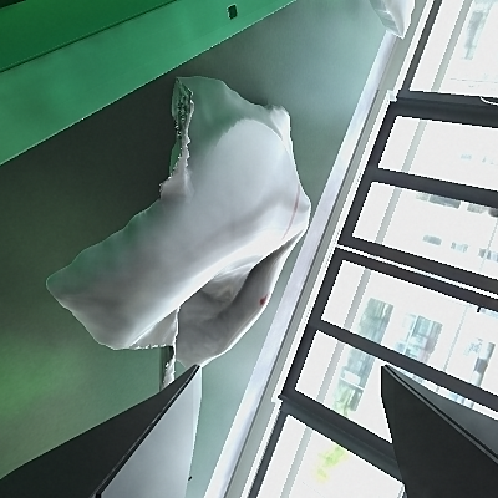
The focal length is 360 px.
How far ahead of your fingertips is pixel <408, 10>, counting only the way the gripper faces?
0.246 meters
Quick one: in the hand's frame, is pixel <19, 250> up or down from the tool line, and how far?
0.048 meters up
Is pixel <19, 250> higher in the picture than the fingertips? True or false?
True
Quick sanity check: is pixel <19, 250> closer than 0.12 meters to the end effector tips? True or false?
False
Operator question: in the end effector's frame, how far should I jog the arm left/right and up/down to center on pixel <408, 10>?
0.141 meters to the right; 0.306 meters up
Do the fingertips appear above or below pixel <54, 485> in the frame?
Above
